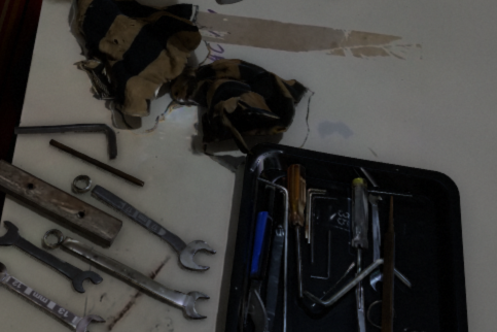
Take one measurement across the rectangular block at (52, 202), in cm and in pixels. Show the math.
Real size ≈ 3.2 cm
Opposite edges: (47, 214), (60, 188)
Apparent size = √((60 − 47)² + (214 − 188)²) = 29 px
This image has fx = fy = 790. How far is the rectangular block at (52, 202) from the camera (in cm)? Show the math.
Depth = focal length × real size ÷ apparent size = 790 × 3.2 ÷ 29 = 87.2 cm
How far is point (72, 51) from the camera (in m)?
1.059
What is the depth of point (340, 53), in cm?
114.2
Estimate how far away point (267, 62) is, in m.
1.108
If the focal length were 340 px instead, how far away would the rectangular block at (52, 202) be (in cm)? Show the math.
Depth = focal length × real size ÷ apparent size = 340 × 3.2 ÷ 29 = 37.5 cm
